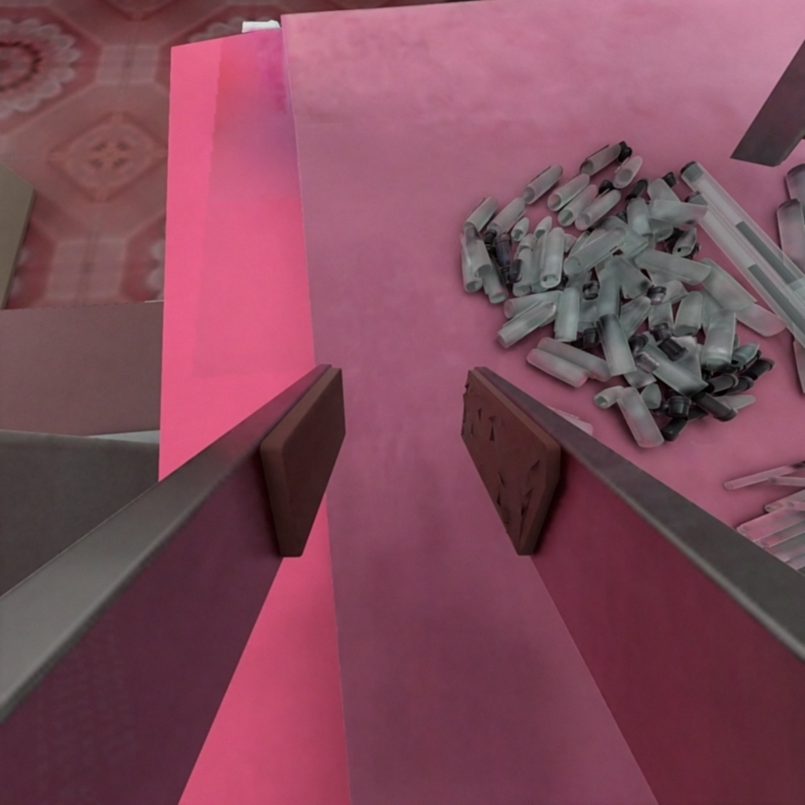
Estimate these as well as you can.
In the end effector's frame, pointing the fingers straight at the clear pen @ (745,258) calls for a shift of 22 cm right and 5 cm up.
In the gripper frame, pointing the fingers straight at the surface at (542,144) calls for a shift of 11 cm right and 14 cm up.
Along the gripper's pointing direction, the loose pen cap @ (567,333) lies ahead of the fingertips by 8 cm.
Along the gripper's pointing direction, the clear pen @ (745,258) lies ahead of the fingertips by 11 cm.
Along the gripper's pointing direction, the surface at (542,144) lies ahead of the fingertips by 18 cm.
